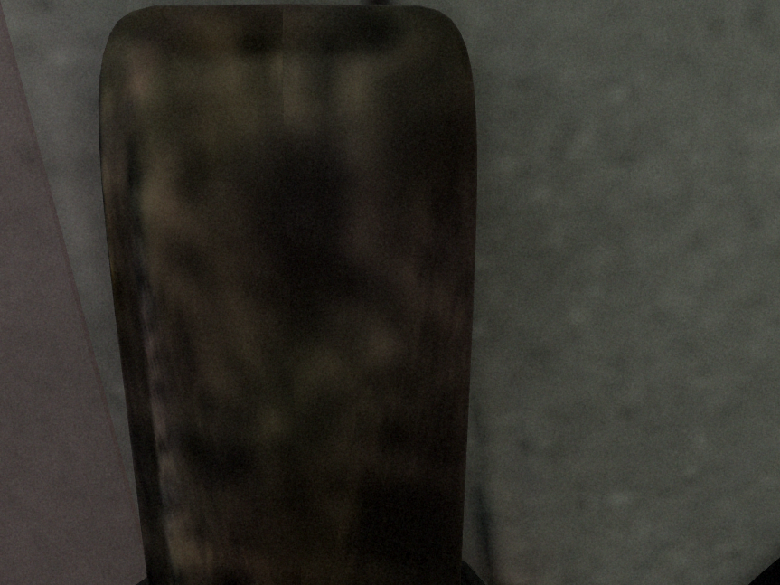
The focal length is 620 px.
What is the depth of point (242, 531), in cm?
9.3
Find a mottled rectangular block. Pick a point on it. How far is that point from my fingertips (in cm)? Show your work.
Where the fingertips would meet: pixel (313, 555), depth ≈ 11.6 cm
Mottled rectangular block: pixel (317, 122), depth ≈ 7.7 cm
Forward = object depth - fingertip depth = 7.7 - 11.6 = -3.9 cm
Right of the fingertips ≈ 0.4 cm
Down from the fingertips ≈ -6.9 cm
Total distance = √(forward² + right² + down²) = √((-3.9)² + 0.4² + (-6.9)²) = 7.9 cm
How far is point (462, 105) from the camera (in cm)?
7.7
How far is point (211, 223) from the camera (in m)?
0.080
